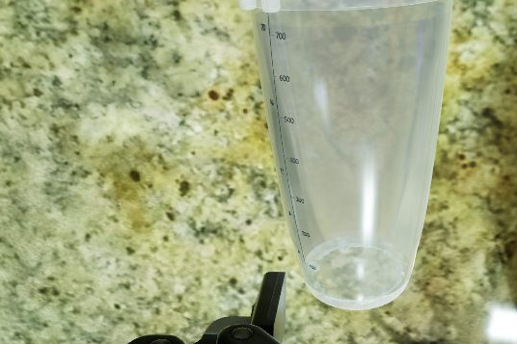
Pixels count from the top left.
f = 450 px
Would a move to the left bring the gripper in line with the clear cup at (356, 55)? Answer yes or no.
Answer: yes
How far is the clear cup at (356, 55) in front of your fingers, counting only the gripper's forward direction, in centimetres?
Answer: about 2.8 cm
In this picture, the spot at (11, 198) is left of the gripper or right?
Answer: left
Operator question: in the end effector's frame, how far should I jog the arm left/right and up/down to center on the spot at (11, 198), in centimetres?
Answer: 27.2 cm left / 1.1 cm down
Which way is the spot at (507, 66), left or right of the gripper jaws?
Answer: right
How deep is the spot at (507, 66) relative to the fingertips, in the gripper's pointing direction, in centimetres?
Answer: about 11.5 cm
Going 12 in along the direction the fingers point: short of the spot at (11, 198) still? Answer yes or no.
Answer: no
